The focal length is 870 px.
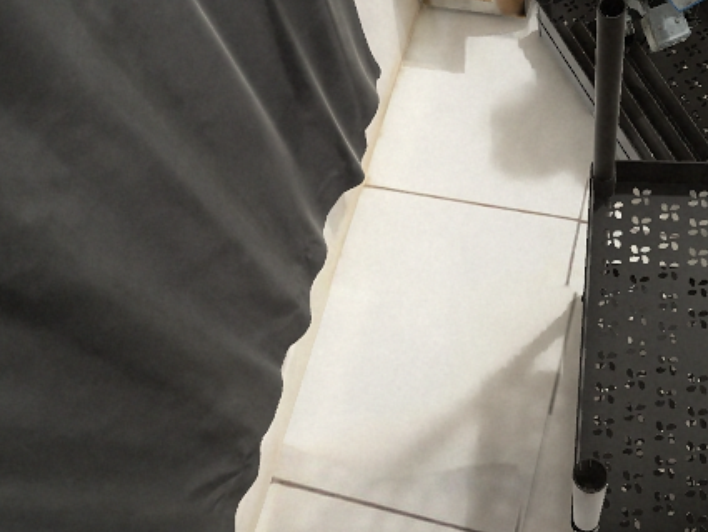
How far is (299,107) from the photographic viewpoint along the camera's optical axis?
2.836 ft

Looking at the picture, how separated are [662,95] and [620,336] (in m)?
0.451

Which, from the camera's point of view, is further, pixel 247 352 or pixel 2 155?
pixel 247 352

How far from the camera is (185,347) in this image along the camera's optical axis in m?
0.735

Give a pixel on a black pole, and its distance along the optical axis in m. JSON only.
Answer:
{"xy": [607, 92], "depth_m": 0.622}

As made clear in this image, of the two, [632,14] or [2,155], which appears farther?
[632,14]

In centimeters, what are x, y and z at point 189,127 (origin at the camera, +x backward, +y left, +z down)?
(-70.2, 13.1, -11.0)

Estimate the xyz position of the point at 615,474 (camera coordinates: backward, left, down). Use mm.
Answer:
(-694, -213, 170)

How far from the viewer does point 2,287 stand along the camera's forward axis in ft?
1.691

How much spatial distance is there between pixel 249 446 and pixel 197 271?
0.219 meters

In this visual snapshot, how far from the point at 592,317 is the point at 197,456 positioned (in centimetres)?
37.7

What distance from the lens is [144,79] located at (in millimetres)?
631

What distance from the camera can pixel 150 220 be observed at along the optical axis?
26.50 inches

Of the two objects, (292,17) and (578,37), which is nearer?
(292,17)

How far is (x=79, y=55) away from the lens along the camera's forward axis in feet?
1.772

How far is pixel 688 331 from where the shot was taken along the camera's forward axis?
28.38 inches

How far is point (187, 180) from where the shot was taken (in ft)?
2.236

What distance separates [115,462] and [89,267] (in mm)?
177
